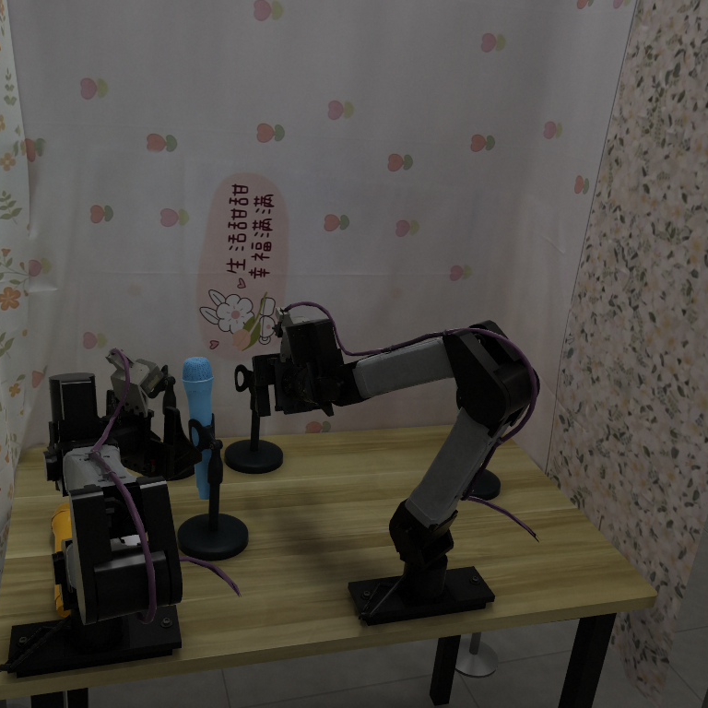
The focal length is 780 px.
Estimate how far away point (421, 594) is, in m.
1.138
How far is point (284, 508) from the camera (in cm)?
138.1
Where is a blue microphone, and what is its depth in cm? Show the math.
Location: (198, 371)
Endpoints: (195, 419), (198, 356)
Apparent span = sqrt((198 - 195)**2 + (419 - 356)**2) = 63 px
True span ~ 9.7 cm
Depth = focal length * true span / apparent span = 780 * 9.7 / 63 = 120.1 cm
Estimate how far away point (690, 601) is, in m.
2.457
